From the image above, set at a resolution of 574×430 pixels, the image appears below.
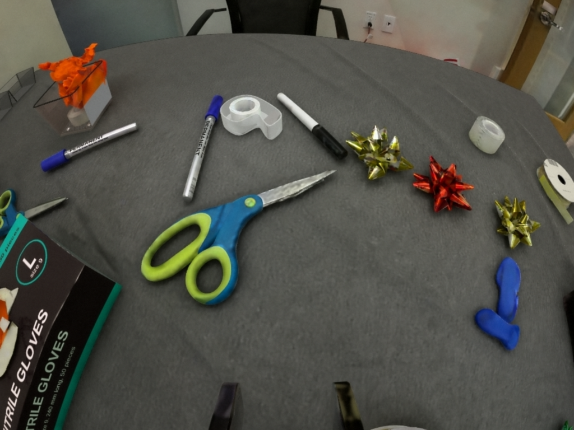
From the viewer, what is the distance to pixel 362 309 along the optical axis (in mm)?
204

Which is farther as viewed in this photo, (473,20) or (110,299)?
(473,20)

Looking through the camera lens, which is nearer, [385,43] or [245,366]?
[245,366]

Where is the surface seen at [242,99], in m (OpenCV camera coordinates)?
(-0.056, -0.145, 0.317)

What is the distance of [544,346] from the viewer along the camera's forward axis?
16.7 cm

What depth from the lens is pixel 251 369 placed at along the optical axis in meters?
0.179

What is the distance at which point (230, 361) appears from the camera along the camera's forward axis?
0.182 metres

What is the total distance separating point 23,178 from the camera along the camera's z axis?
287 mm

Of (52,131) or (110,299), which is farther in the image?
(52,131)

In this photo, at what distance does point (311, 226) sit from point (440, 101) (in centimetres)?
32.4

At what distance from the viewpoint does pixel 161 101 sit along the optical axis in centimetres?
36.0

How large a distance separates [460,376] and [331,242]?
16.8 centimetres

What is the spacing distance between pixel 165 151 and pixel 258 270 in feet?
0.624

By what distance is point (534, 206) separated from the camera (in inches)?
10.24

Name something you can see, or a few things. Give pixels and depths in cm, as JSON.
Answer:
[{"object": "orange gloves", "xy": [72, 82], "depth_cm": 25.2}, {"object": "gold bow", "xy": [386, 155], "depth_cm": 25.7}, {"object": "stationery holder", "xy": [88, 113], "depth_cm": 30.9}, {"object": "marker", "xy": [192, 177], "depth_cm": 26.2}]

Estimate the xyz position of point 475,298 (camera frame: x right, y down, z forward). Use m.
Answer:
(0.175, 0.078, 0.203)

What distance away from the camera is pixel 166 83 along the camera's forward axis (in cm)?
38.9

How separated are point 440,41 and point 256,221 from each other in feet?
6.023
